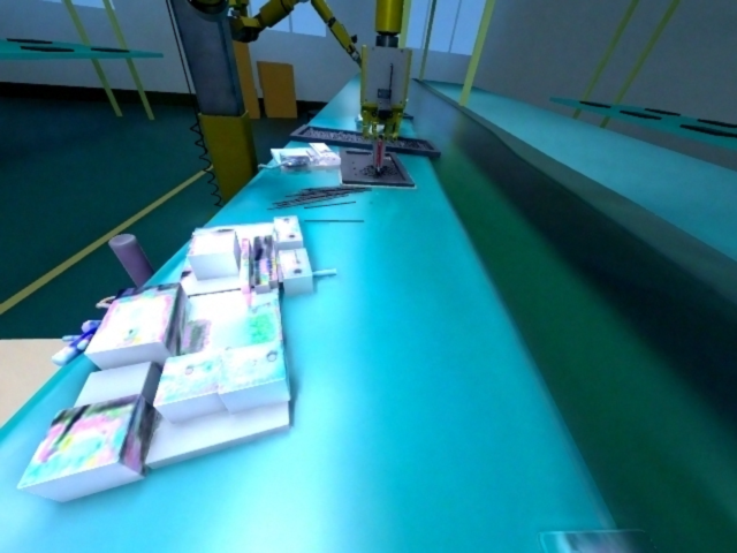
From the camera's viewpoint, the closer of the white jig @ (157, 401) and the small dark grey tray @ (355, 157) is the white jig.
In this image, the depth of the spot at (310, 489) is roughly 18.6 centimeters.
Relative to the camera, the spot at (730, 198) is deeper than the spot at (700, 249) by 27.5 centimeters.
The camera is separated from the spot at (214, 295) by 30.0 centimeters.
